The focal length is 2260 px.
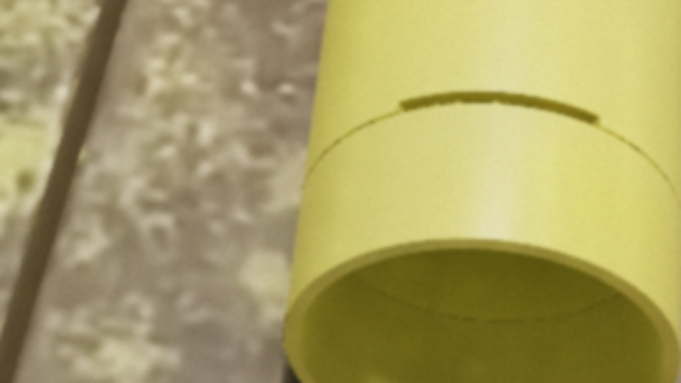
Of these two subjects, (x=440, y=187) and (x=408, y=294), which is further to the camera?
(x=408, y=294)

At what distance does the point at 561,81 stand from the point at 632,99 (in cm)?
1.1

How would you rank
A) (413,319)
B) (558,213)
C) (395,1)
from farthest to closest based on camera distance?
(413,319), (395,1), (558,213)

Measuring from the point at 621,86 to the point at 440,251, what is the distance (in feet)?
0.160

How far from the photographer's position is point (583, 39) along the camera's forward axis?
294 millimetres

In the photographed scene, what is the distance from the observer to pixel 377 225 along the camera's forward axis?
10.99 inches

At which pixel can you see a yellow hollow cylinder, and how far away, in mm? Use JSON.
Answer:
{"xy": [399, 377], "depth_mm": 316}

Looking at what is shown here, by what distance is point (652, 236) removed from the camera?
0.936 ft

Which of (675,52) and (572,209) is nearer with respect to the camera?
(572,209)

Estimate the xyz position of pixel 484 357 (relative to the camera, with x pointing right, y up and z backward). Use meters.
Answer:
(0.020, -0.024, -0.321)

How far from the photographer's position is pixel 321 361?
12.02 inches

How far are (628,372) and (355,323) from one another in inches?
1.51

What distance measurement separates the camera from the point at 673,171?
0.976ft

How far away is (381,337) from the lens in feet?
1.043

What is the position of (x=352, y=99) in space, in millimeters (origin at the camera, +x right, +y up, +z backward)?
(2, 12, -297)

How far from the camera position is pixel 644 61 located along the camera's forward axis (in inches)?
11.80

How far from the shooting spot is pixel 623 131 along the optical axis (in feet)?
0.951
